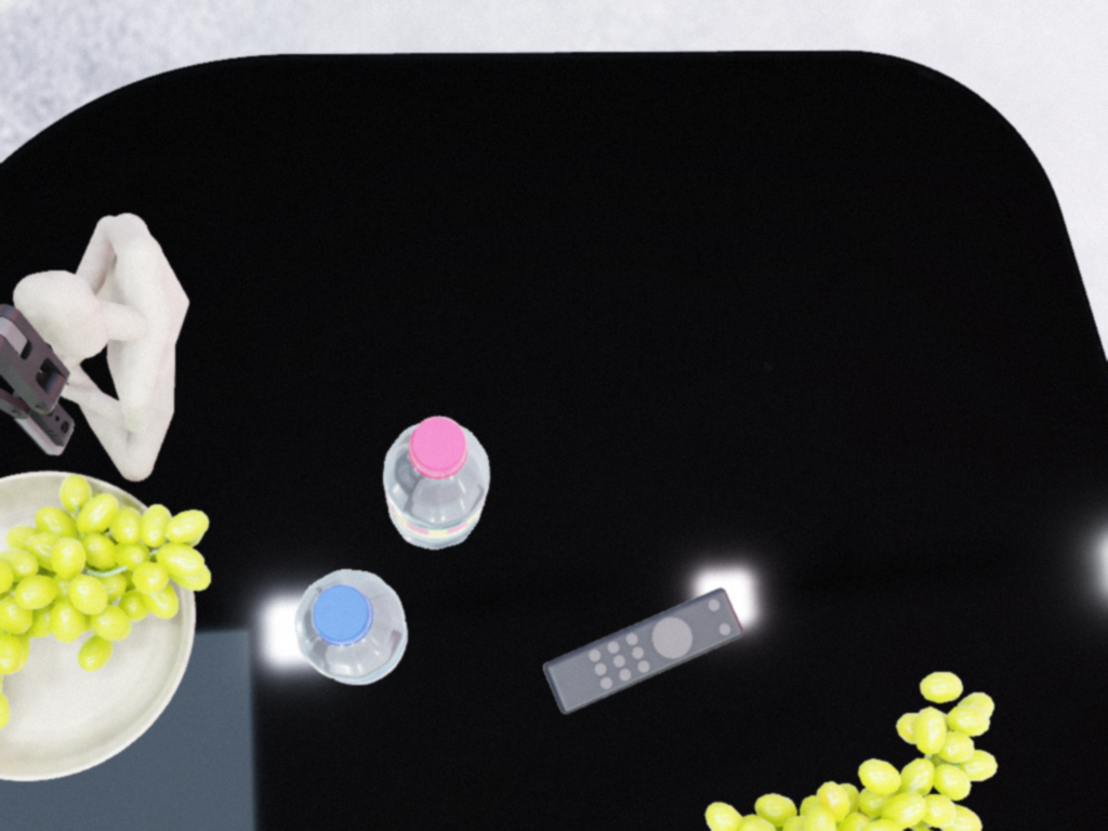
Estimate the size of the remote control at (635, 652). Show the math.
Actual span ≈ 13.8 cm
Edge pixels: (551, 690), (734, 609)
Span in the image = √((734 − 551)² + (690 − 609)²) = 200 px
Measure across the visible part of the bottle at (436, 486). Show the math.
Actual span ≈ 6.0 cm
Edge pixels: (384, 485), (487, 488)
Span in the image = √((487 − 384)² + (488 − 485)²) = 103 px
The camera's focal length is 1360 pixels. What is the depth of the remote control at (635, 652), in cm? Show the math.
Depth = focal length × actual span ÷ span in the image = 1360 × 13.8 ÷ 200 = 93.8 cm
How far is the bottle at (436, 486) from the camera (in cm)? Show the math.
Depth = focal length × actual span ÷ span in the image = 1360 × 6.0 ÷ 103 = 79.2 cm
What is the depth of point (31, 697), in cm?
89.3
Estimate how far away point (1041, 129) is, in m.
1.477
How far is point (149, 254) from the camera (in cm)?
78.5
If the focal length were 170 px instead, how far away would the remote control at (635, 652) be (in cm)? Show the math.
Depth = focal length × actual span ÷ span in the image = 170 × 13.8 ÷ 200 = 11.7 cm
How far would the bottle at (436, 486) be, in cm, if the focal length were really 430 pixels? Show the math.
Depth = focal length × actual span ÷ span in the image = 430 × 6.0 ÷ 103 = 25.0 cm
